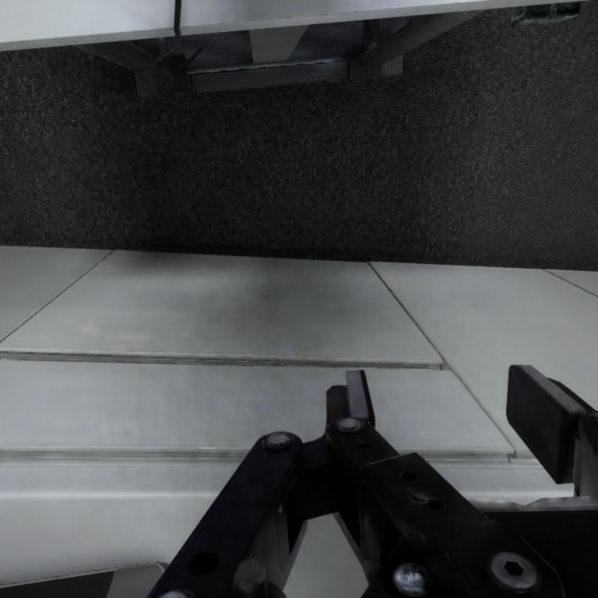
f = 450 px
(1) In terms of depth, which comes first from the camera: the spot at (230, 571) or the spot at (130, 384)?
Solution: the spot at (230, 571)
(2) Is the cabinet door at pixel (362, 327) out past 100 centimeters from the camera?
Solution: no
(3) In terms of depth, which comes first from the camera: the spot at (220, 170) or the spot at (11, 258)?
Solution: the spot at (11, 258)
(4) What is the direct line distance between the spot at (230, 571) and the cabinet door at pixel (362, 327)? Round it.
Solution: 66 centimeters
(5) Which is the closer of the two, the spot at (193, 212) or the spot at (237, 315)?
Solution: the spot at (237, 315)
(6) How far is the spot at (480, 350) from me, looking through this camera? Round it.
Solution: 67 centimeters
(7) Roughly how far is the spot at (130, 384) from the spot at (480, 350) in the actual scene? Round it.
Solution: 49 centimeters
